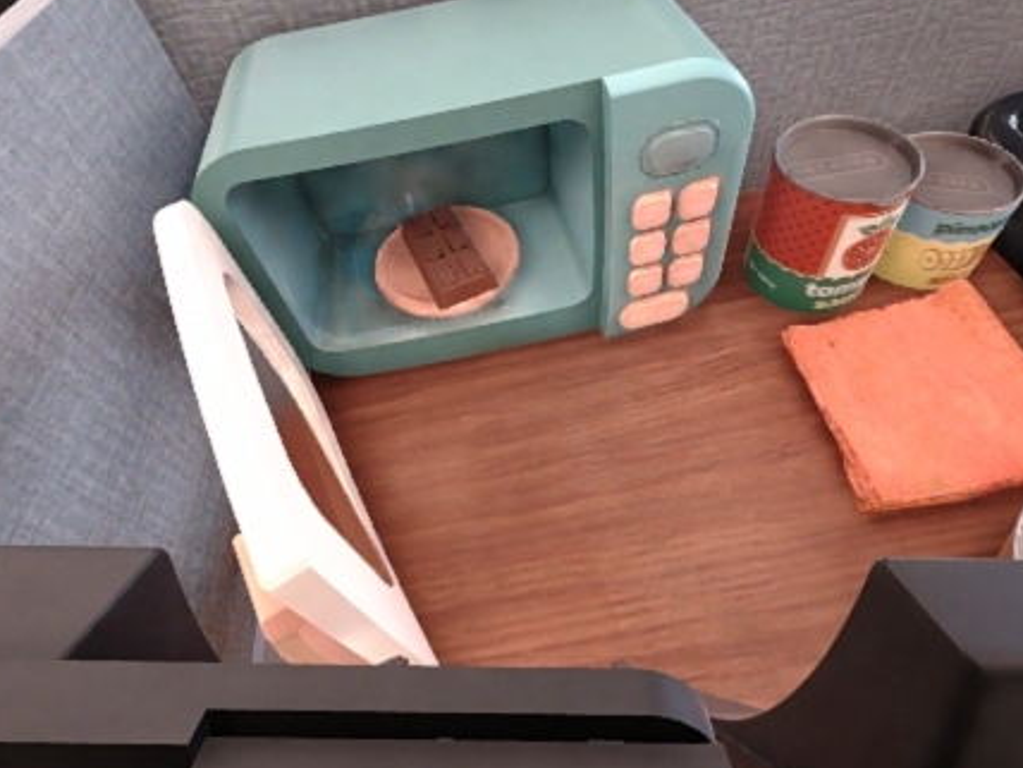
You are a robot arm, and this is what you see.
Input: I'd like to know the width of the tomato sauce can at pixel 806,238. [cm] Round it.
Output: 7
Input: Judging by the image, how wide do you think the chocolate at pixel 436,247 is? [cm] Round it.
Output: 3
